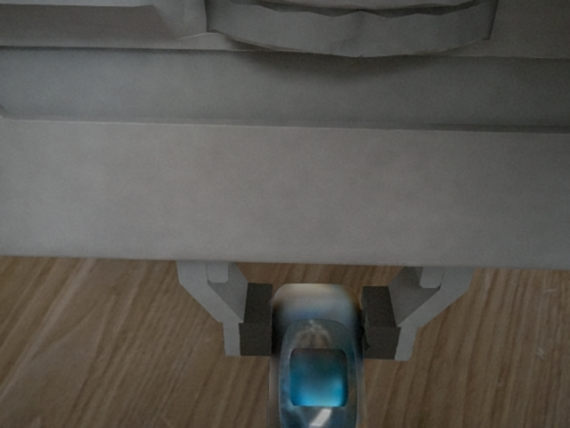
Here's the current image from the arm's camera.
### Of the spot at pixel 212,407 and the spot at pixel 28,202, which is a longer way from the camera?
The spot at pixel 212,407

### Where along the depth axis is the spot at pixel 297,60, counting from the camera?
About 103 millimeters

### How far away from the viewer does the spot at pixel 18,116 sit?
About 110 millimeters

